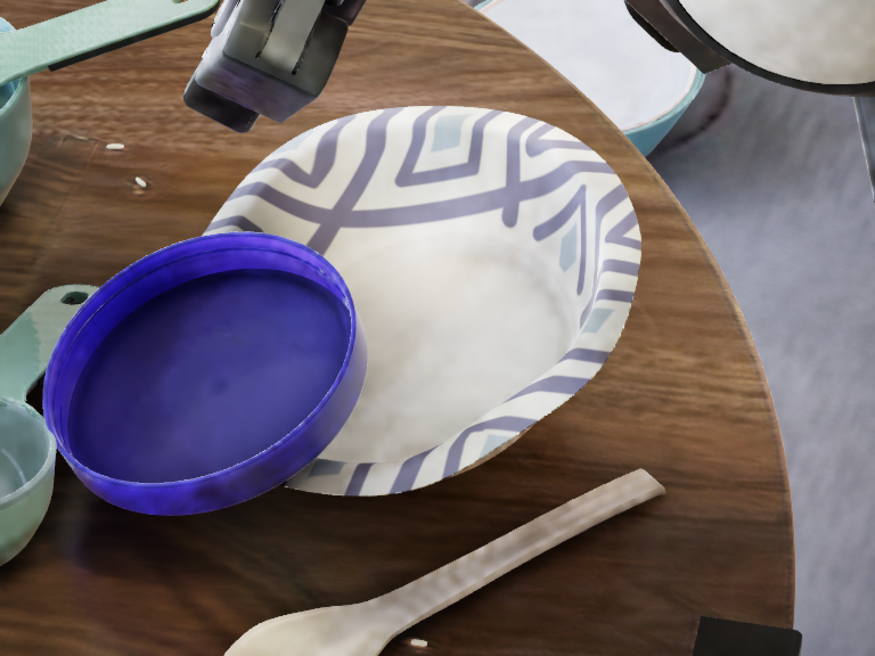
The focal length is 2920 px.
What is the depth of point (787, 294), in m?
1.928
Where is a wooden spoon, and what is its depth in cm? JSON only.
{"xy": [395, 609], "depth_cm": 81.3}
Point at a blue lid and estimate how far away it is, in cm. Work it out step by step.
Position in the image: (252, 310)
Endpoints: (57, 445), (354, 303)
Apparent size = √((354 - 57)² + (445 - 303)²) = 329 px
Physical size ≈ 9.5 cm
Depth = focal length × physical size / apparent size = 2920 × 9.5 / 329 = 84.3 cm
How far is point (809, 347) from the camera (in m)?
1.891
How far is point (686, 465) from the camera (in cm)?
86.3
